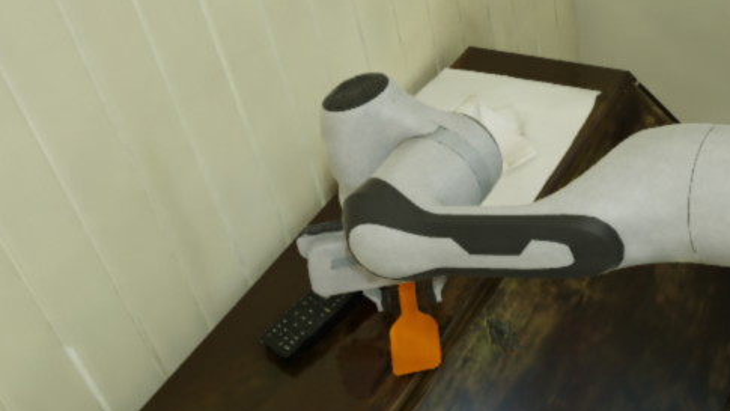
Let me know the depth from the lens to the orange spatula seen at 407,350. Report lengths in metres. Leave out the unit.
1.038
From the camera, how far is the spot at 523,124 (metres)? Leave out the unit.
1.313
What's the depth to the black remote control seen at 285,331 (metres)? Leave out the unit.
1.080
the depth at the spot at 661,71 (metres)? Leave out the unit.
1.885
